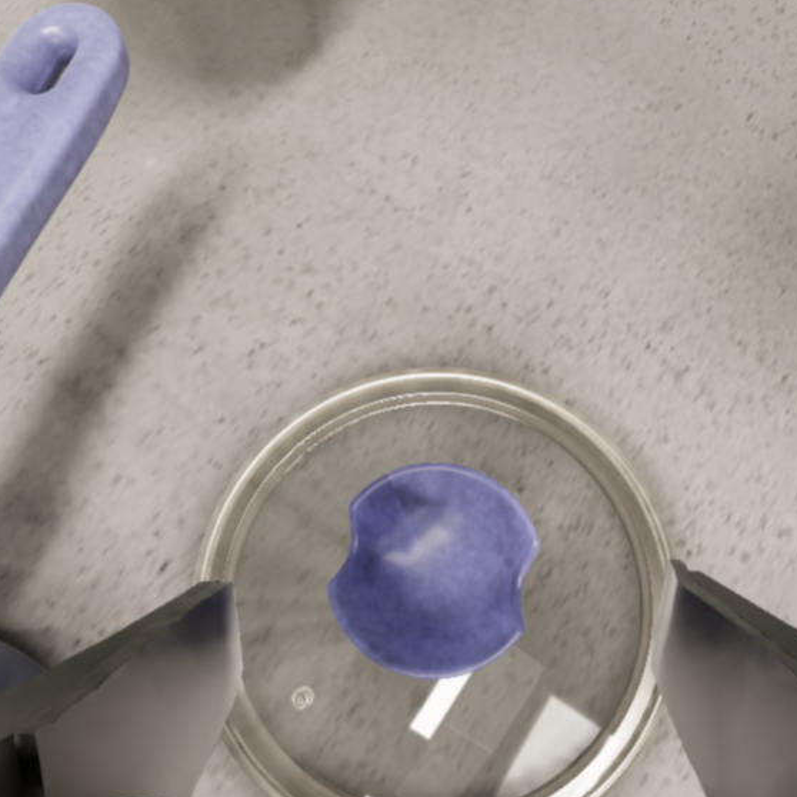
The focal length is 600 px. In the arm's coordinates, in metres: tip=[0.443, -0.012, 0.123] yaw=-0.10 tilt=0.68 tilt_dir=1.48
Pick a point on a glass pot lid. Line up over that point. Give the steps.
Glass pot lid: at (430, 736)
Going straight down, the gripper lands at: (444, 625)
Error right in the image: about -0.005 m
Error up in the image: about -0.032 m
Image right, in the arm's axes = (cos(yaw), sin(yaw)) = (cos(-0.10), sin(-0.10)) = (0.995, -0.100)
Image up, in the arm's axes = (-sin(yaw), cos(yaw)) = (0.100, 0.995)
Move = error right * image right + error up * image up = -0.005 * (0.995, -0.100) + (-0.032) * (0.100, 0.995) = (-0.008, -0.031) m
Goal = tip + move = (0.443, -0.012) + (-0.008, -0.031) = (0.435, -0.043) m
Distance to move = sqrt((-0.008)^2 + (-0.031)^2) = 0.032 m
Already lined up (within 0.02 m)? 0.032 >= 0.02, so no
